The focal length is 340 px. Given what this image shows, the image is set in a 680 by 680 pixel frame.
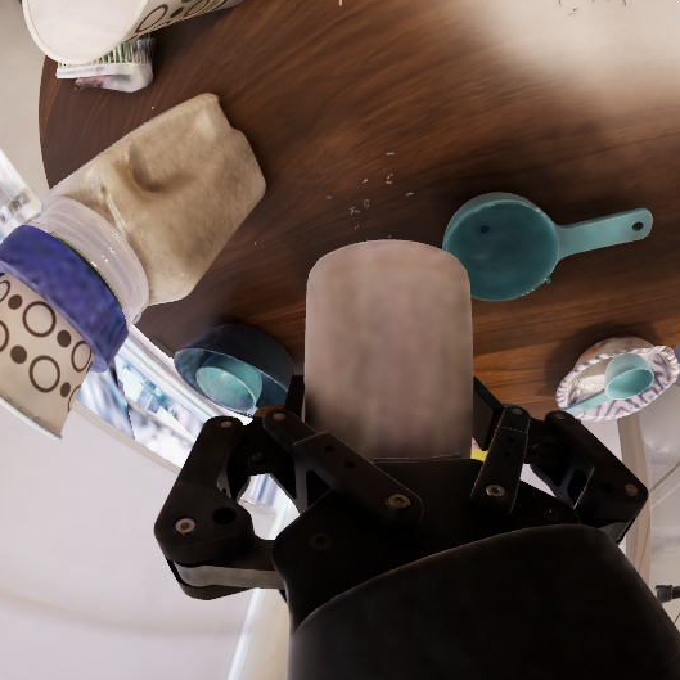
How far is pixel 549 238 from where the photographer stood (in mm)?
190

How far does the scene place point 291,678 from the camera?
0.114ft

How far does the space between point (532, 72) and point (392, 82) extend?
3.39 inches

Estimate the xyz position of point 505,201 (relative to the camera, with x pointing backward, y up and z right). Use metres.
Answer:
(-0.167, 0.080, 0.095)

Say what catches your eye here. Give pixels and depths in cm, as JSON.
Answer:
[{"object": "blue ring", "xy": [93, 309], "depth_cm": 12.7}, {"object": "patterned cup", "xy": [50, 355], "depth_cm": 11.1}, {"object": "clear jar", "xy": [196, 160], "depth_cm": 17.7}, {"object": "teal measuring scoop", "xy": [508, 250], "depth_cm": 22.6}]

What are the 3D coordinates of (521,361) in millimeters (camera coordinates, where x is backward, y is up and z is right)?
(-334, -24, 199)

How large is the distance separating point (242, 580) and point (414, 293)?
0.11m

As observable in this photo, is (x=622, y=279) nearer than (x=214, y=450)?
No

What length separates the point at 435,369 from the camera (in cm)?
11.9

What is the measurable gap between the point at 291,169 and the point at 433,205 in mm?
108

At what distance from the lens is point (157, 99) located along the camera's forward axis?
0.19 m

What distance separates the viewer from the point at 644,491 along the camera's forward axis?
0.07 m

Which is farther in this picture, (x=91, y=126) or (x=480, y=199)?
(x=91, y=126)

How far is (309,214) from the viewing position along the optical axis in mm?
257

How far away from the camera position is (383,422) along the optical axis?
0.12 metres

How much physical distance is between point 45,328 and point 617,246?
1.198ft

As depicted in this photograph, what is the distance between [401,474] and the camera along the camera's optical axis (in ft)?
0.30
